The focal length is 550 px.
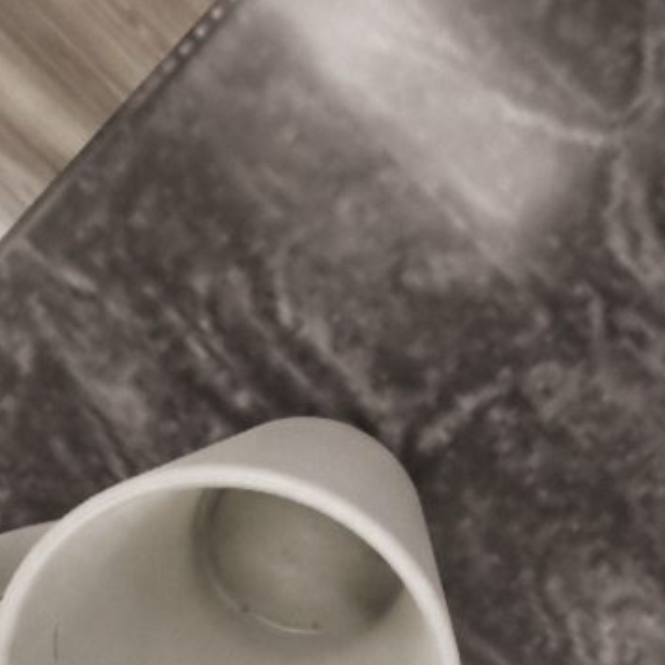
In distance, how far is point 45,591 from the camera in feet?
0.313

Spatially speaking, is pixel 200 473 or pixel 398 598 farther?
pixel 398 598

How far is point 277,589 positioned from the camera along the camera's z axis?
17.1 cm

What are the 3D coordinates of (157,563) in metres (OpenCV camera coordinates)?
(-0.048, 0.067, 0.147)

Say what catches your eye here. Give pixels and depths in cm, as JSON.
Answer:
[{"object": "white mug", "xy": [174, 621], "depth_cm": 14.6}]

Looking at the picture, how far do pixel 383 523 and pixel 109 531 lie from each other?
0.058 m

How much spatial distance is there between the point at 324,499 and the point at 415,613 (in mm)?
70

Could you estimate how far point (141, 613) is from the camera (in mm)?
134

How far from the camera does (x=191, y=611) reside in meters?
0.156

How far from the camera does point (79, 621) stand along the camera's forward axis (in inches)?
4.33

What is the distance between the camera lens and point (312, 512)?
172mm

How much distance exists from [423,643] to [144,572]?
75 millimetres

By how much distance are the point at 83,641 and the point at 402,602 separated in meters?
0.087

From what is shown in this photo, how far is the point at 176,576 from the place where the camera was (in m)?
0.157

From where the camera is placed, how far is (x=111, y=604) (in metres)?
0.122

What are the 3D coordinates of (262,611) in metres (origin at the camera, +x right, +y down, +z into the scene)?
(-0.023, 0.097, 0.171)
